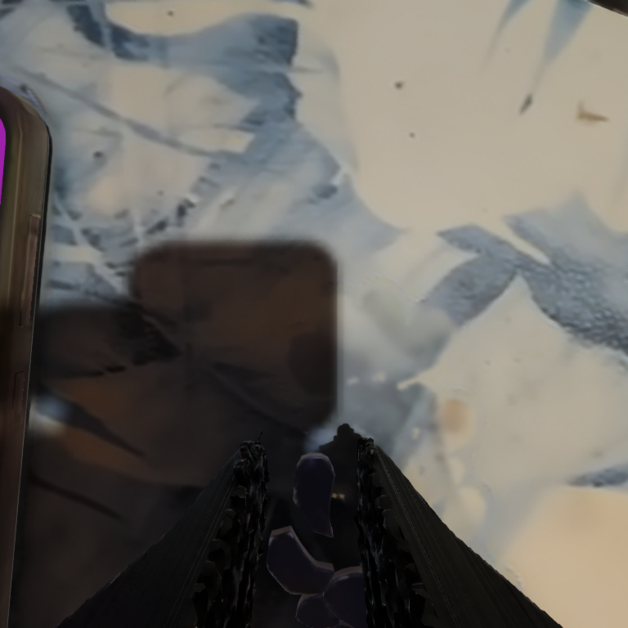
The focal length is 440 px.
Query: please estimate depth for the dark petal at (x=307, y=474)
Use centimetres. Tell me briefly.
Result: Approximately 10.1 cm.
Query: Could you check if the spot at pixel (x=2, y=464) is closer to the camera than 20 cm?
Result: yes
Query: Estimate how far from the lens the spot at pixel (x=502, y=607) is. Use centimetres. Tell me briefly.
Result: About 4.7 cm.
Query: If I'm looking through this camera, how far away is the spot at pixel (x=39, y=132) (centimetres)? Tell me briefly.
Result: Depth: 9.5 cm.
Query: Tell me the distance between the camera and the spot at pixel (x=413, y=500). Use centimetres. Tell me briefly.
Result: Looks like 7.0 cm.
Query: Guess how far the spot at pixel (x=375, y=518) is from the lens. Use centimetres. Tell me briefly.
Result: About 7.3 cm.
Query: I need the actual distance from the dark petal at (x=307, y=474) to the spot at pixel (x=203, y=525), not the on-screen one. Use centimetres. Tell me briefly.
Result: About 4.2 cm, straight-line.
